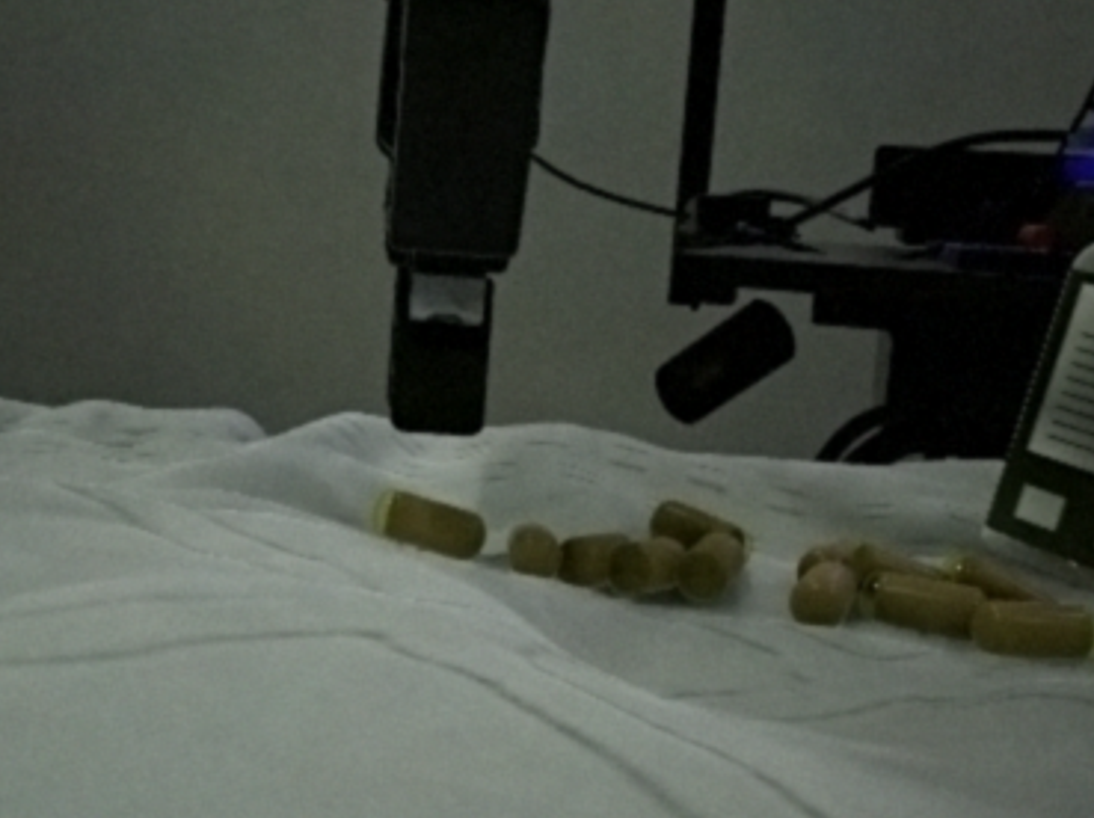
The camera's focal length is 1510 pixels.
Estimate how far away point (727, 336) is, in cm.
131.6
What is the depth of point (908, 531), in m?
0.422
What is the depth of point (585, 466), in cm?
43.5
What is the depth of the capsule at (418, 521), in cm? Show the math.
Real span ≈ 2.8 cm
Edges: (373, 507), (483, 542)
Apparent span = √((483 − 373)² + (542 − 507)²) = 115 px
Distance from the camera = focal length × real span / apparent span = 1510 × 2.8 / 115 = 36.8 cm
